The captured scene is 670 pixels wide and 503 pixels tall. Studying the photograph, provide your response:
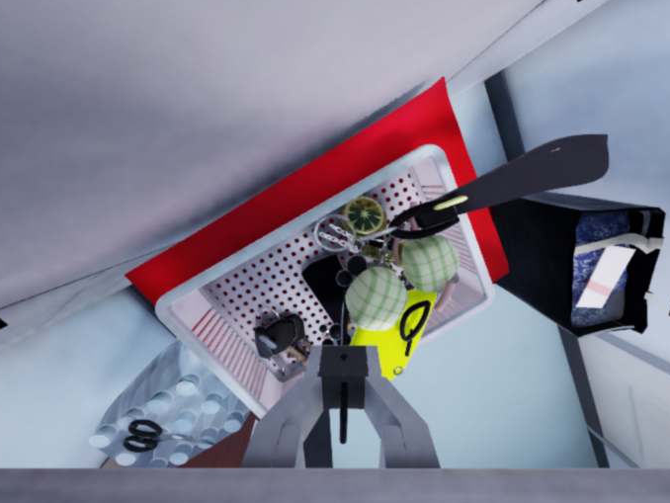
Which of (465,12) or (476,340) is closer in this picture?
(465,12)

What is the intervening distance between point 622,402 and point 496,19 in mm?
1629

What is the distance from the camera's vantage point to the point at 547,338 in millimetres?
1029

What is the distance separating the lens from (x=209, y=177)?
131 millimetres

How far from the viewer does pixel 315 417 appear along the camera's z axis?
0.085m

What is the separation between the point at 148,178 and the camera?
0.092 metres

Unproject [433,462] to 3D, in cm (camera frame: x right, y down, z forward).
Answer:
(2.6, 5.4, 5.6)

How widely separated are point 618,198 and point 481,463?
1.548 m

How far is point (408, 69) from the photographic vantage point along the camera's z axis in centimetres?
13.4

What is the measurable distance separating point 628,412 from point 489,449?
66.8 cm

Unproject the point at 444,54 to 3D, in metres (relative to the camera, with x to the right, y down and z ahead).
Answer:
(0.079, -0.139, 0.144)

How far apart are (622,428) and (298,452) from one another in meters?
1.864

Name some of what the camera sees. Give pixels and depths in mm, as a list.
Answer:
- keychain [368,301]: 112 mm
- black handled scissors [144,436]: 431 mm

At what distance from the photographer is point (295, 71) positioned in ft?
0.238

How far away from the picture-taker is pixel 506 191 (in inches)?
4.22

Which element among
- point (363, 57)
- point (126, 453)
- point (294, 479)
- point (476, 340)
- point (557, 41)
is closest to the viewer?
point (294, 479)

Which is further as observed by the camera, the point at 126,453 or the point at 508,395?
the point at 508,395

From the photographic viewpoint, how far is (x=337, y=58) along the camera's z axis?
78 mm
